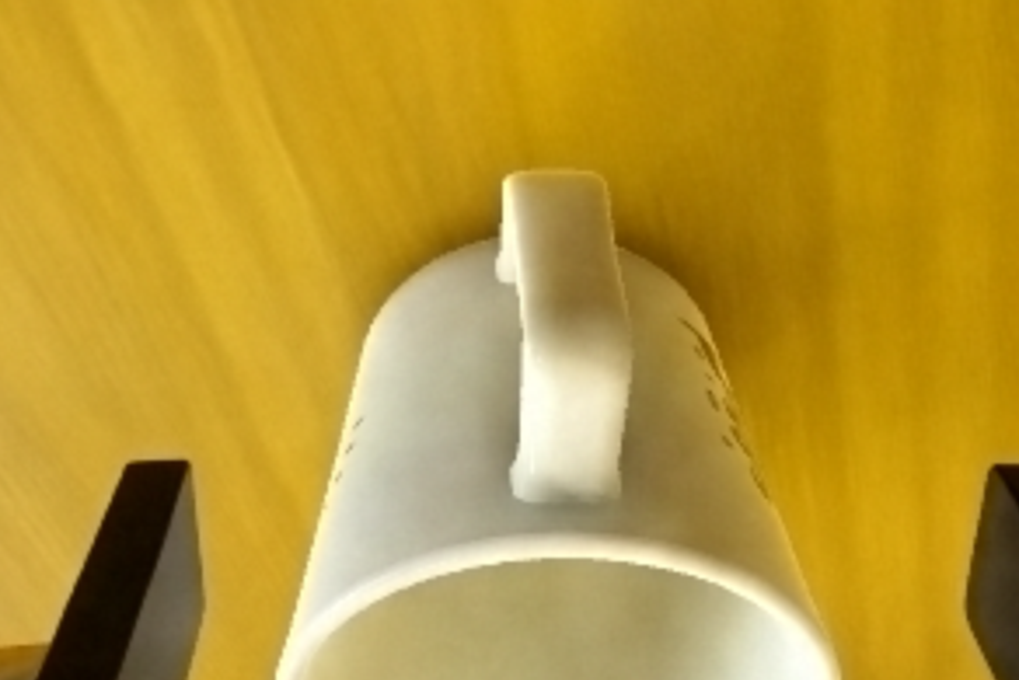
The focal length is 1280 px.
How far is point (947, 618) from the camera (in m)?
0.353
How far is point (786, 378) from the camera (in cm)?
29.7
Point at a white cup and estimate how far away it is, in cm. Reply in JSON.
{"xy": [556, 416], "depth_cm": 18.7}
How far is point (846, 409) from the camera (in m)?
0.303
